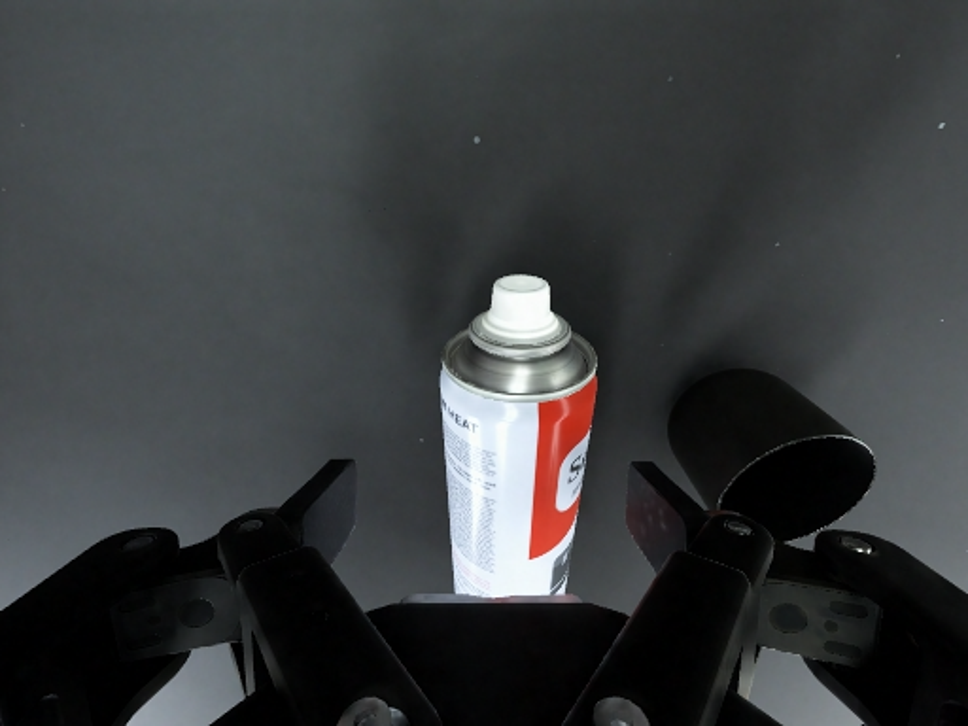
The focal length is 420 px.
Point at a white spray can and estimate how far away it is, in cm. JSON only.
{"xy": [503, 424], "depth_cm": 12.0}
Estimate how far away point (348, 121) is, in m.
0.124
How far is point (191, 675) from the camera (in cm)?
27.5
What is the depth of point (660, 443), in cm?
19.9
